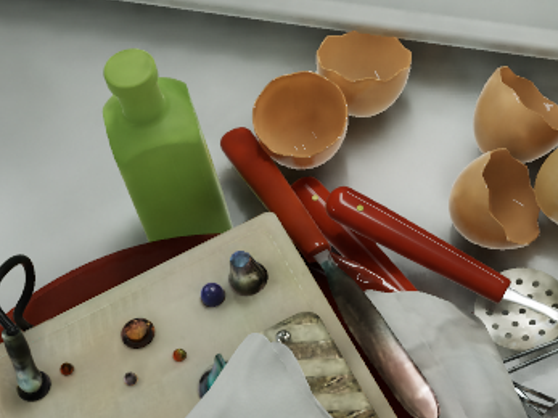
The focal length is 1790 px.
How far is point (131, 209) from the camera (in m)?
0.845
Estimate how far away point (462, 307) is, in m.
0.798
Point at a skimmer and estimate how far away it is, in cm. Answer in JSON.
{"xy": [481, 303], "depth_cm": 79.3}
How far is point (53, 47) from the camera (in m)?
0.901
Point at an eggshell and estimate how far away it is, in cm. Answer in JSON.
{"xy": [293, 108], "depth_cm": 84.7}
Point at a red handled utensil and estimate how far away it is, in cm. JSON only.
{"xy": [250, 147], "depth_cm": 82.6}
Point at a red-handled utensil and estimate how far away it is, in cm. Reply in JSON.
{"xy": [386, 232], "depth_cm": 79.0}
